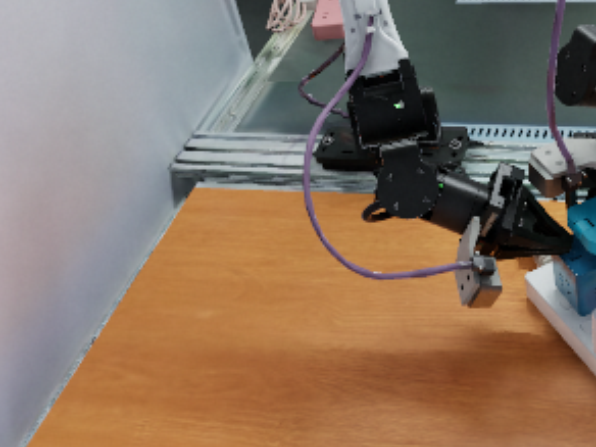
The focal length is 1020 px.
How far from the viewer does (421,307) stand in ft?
3.72

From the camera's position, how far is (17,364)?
118.6 centimetres

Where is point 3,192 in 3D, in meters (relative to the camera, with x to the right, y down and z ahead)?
(-0.316, -0.033, 1.151)

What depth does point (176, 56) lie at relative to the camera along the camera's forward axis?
147.0 cm

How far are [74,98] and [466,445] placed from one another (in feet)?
2.06

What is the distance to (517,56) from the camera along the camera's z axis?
4.940ft

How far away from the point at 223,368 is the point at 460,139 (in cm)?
44.8

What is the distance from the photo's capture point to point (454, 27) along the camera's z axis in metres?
1.61

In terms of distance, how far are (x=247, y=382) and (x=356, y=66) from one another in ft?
1.18

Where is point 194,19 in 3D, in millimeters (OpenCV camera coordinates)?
(-148, -297, 1512)

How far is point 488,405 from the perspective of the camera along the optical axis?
39.59 inches

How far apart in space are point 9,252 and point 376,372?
0.42 metres

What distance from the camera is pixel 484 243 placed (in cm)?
100.7

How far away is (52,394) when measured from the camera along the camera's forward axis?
1.23m

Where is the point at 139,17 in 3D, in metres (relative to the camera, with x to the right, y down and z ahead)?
(-0.206, -0.272, 1.379)

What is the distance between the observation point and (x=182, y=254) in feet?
4.28
